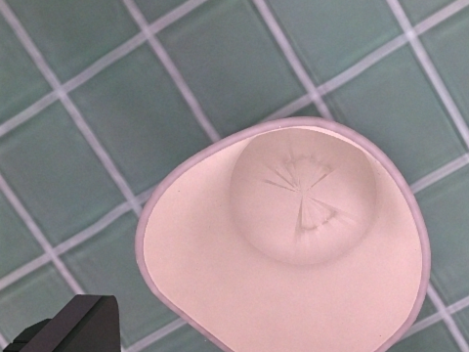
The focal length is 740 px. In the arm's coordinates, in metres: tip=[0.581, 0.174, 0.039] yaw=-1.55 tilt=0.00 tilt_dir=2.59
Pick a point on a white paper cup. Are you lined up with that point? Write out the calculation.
White paper cup: at (319, 280)
Where the gripper would land: (341, 202)
Gap right in the image ~ -0.006 m
Gap up in the image ~ -0.024 m
Image right, in the arm's axes = (cos(yaw), sin(yaw)) = (cos(-1.55), sin(-1.55)) = (0.021, -1.000)
Image up, in the arm's axes = (-sin(yaw), cos(yaw)) = (1.000, 0.021)
Move = gap right * image right + gap up * image up = -0.006 * (0.021, -1.000) + (-0.024) * (1.000, 0.021) = (-0.024, 0.005) m
Goal = tip + move = (0.581, 0.174) + (-0.024, 0.005) = (0.557, 0.179) m
Distance to move = sqrt((-0.024)**2 + 0.005**2) = 0.025 m
Lined up (within 0.02 m)? 0.025 >= 0.02, so no
